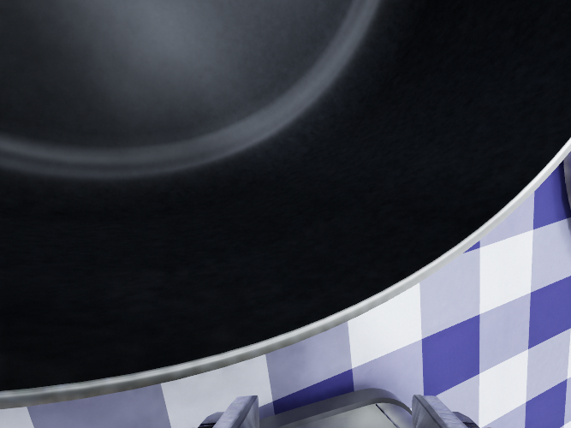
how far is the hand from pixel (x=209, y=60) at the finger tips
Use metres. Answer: 0.128 m
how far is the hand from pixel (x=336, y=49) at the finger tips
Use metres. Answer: 0.137 m
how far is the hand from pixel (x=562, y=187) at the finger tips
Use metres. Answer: 0.210 m
